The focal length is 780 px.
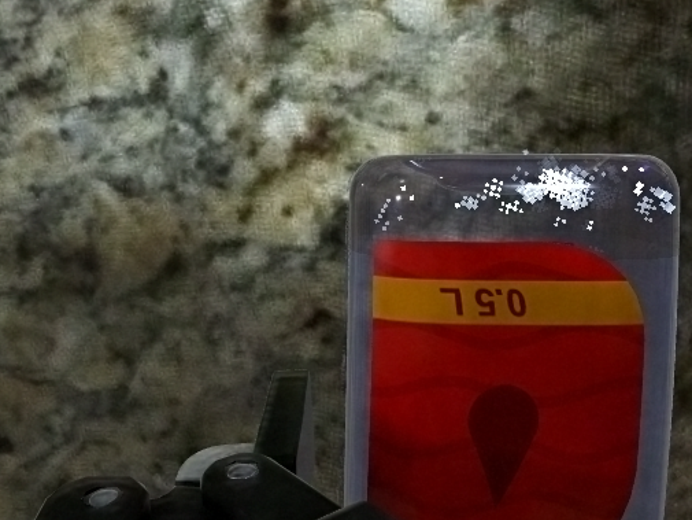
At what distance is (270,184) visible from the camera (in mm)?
198

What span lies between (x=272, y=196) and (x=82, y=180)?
0.05 m

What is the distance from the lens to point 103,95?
0.20 meters

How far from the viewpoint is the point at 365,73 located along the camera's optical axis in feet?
0.64

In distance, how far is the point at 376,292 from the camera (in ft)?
0.47

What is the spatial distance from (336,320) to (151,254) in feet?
0.16

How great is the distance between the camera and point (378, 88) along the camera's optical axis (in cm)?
19.5

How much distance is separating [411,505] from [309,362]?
0.07 m

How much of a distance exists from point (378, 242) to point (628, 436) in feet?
0.19

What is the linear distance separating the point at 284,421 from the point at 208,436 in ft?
0.26

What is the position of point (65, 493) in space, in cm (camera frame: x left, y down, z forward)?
(3.9, 3.2, 10.7)

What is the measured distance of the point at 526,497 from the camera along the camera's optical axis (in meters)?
0.14

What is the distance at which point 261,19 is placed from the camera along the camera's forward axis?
194 millimetres

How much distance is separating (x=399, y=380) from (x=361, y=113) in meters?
0.08

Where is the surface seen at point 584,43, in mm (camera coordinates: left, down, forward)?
(-58, -53, 193)

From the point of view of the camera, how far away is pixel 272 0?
19.4cm

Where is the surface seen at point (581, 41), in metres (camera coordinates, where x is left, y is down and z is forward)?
(-0.058, -0.053, 0.193)

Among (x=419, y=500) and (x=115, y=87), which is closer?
(x=419, y=500)

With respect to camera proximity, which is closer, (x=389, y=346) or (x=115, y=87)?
(x=389, y=346)

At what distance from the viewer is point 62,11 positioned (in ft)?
0.64

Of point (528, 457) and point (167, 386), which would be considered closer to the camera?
point (528, 457)
